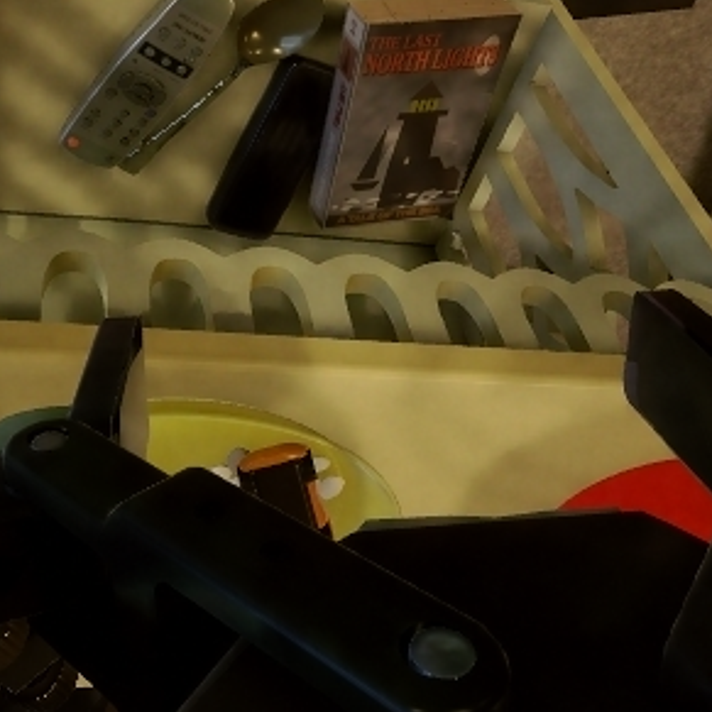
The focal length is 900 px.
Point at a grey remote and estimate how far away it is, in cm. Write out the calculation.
Position in the image: (138, 64)
Edge pixels: (120, 45), (183, 92)
Apparent size = sqrt((183 - 120)**2 + (92 - 45)**2) = 79 px
Real size ~ 5.0 cm
Depth = focal length * real size / apparent size = 900 * 5.0 / 79 = 57.0 cm
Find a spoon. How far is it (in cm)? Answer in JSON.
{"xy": [287, 13], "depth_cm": 57.6}
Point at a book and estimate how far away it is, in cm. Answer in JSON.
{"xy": [417, 108], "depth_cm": 60.1}
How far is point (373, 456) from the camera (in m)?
0.34
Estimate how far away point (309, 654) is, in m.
0.07
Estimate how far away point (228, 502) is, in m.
0.09
